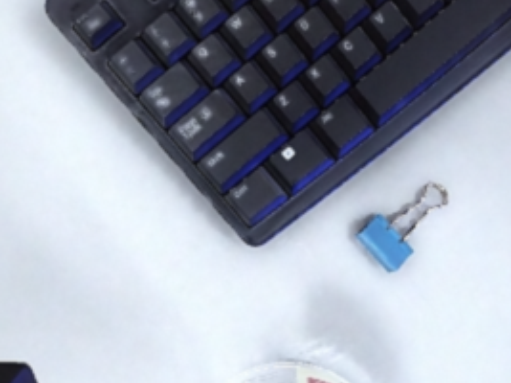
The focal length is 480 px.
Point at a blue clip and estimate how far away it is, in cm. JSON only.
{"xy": [379, 242], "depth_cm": 23.1}
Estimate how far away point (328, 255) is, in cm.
24.0
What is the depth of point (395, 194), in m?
0.241
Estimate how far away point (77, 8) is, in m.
0.208
